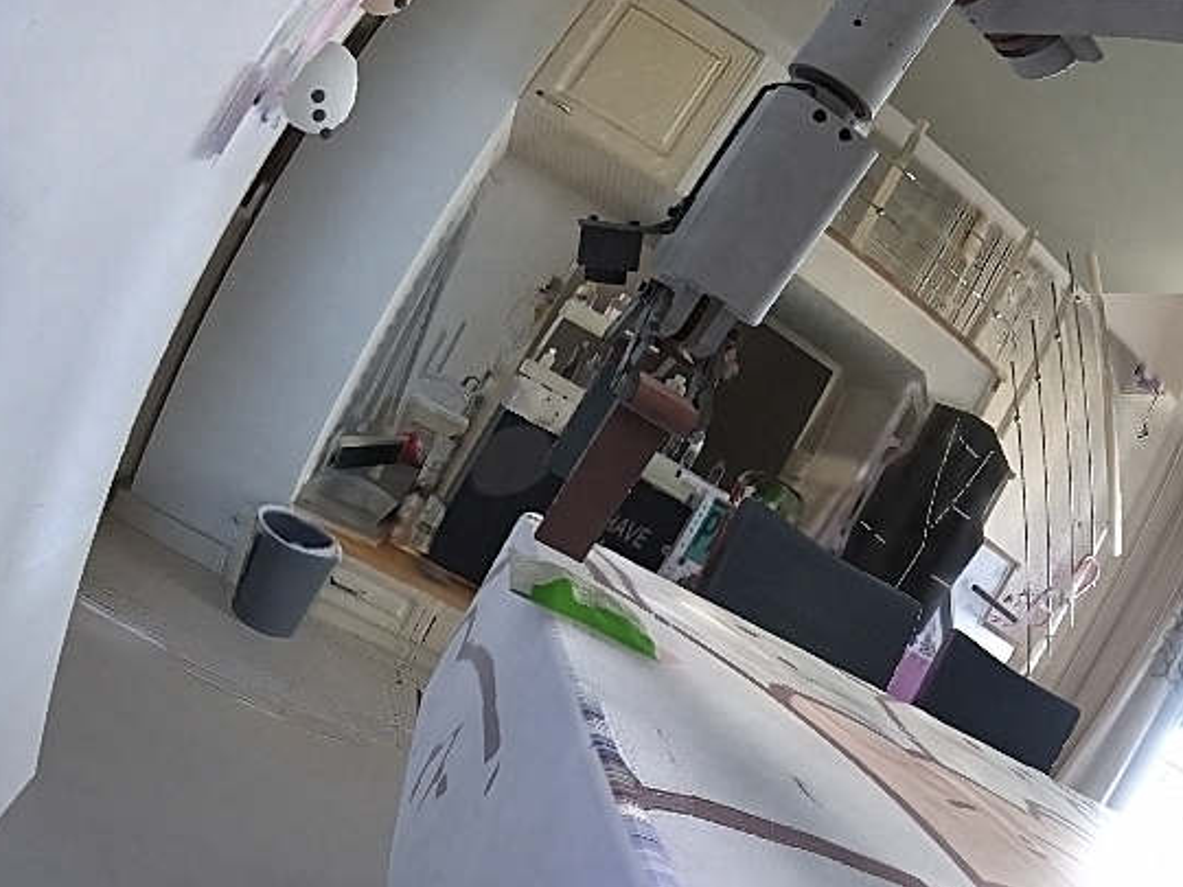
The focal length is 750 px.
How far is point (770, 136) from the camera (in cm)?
22.7
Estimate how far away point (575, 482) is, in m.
0.267
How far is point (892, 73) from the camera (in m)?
0.241
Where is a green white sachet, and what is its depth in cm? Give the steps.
Pixel: (572, 601)
Edge pixels: (510, 567), (645, 631)
Size in the image = sqrt((645 - 510)**2 + (631 - 567)**2) = 149 px
Physical size ~ 6.3 cm
Depth = focal length * physical size / size in the image = 750 * 6.3 / 149 = 31.7 cm
